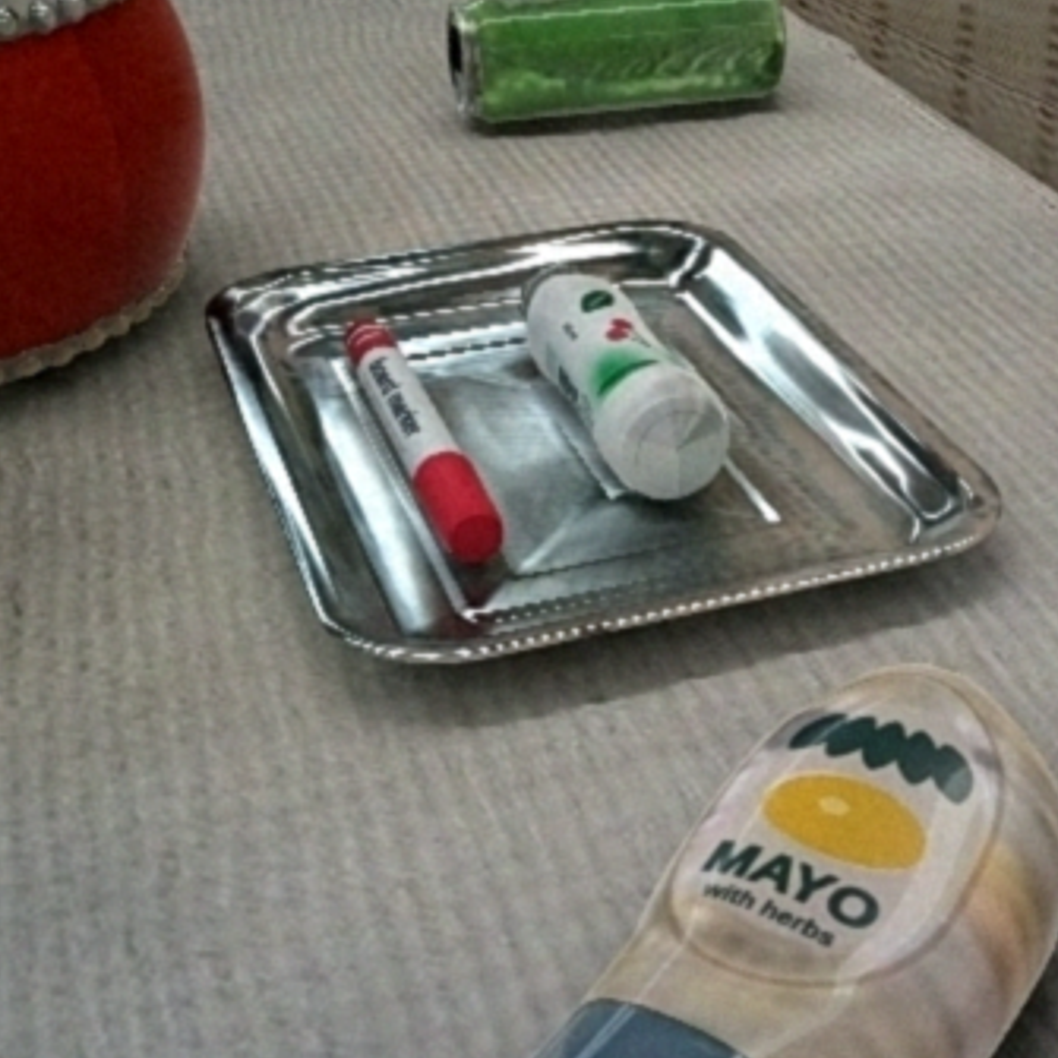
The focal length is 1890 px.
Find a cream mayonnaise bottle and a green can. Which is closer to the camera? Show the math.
Cream mayonnaise bottle: pixel (854, 983), depth ≈ 32.2 cm
Green can: pixel (642, 48), depth ≈ 84.2 cm
Compare the depths: 32.2 < 84.2
Answer: cream mayonnaise bottle
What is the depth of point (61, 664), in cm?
47.7
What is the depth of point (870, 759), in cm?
36.3
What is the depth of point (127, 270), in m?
0.620
